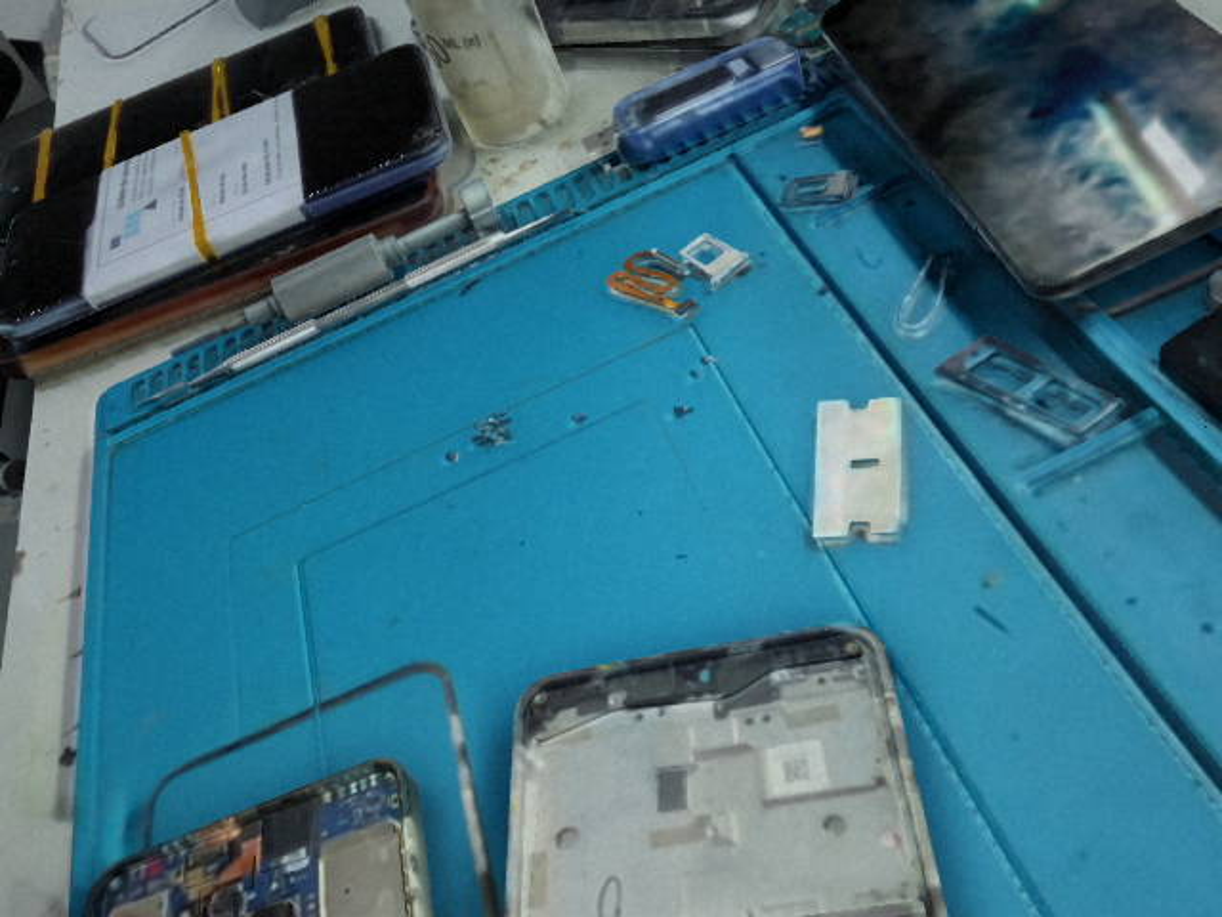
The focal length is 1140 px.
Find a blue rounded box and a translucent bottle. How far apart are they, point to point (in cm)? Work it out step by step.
Blue rounded box: pixel (739, 75), depth ≈ 35.4 cm
Translucent bottle: pixel (522, 96), depth ≈ 38.8 cm
Gap across the image ≈ 7.0 cm
Depth gap = 38.8 - 35.4 = 3.4 cm
Straight-line distance = √(gap across the image² + depth gap²) = √(7.0² + 3.4²) = 7.8 cm
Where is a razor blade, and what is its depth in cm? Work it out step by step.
Location: (867, 434)
Edge pixels: (815, 468), (900, 468)
Span in the image = 900 - 815 = 85 px
Actual span ≈ 1.9 cm
Distance = focal length · actual span / span in the image = 1140 · 1.9 / 85 = 25.5 cm
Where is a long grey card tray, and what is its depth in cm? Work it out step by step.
Location: (986, 348)
Edge pixels: (958, 352), (1105, 417)
Span in the image = √((1105 - 958)² + (417 - 352)²) = 161 px
Actual span ≈ 3.7 cm
Distance = focal length · actual span / span in the image = 1140 · 3.7 / 161 = 26.2 cm
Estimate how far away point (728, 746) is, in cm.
21.8
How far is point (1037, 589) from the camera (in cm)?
22.7
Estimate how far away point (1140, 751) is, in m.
0.201
